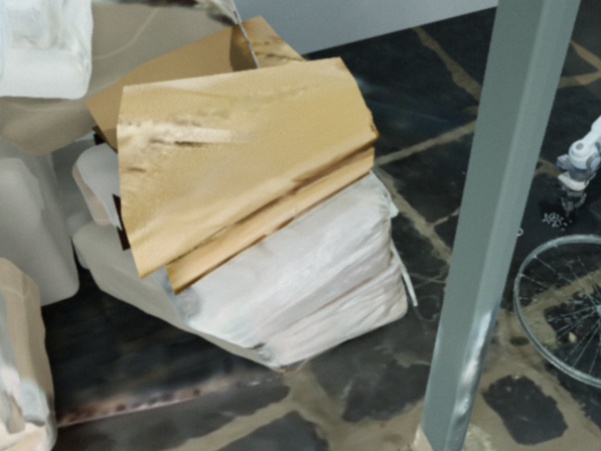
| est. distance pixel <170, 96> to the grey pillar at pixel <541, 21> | 119 cm |
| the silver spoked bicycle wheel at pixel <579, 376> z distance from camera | 199 cm |
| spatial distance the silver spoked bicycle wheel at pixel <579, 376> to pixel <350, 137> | 97 cm |
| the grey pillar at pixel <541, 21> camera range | 95 cm |
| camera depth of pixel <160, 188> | 177 cm |
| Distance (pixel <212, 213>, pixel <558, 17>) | 101 cm |
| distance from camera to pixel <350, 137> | 187 cm |
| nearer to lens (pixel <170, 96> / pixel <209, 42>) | Pixel <170, 96> |
